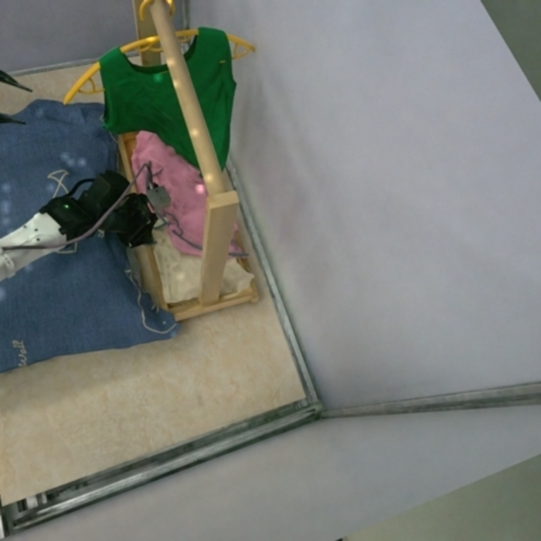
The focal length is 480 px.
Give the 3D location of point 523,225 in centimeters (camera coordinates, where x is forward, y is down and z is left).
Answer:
(43.3, -4.1, -22.9)

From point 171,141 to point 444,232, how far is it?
2.948 feet

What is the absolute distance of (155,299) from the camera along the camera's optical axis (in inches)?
47.78

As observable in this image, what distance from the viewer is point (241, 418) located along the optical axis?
1.148 metres

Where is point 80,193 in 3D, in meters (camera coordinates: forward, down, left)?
(1.104, -0.178, 0.438)

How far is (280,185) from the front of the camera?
1074mm

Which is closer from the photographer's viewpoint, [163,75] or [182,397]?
[163,75]

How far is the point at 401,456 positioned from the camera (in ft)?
1.375

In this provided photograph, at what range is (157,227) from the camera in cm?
119.7

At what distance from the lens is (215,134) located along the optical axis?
3.809 feet

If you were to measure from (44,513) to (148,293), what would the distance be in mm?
541

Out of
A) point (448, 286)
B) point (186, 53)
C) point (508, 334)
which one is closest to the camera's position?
point (508, 334)

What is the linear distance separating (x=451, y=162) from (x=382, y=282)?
260 mm

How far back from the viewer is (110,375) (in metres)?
1.140

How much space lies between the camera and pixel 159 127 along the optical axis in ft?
3.972

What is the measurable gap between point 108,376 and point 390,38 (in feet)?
3.100

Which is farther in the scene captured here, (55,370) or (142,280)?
(142,280)
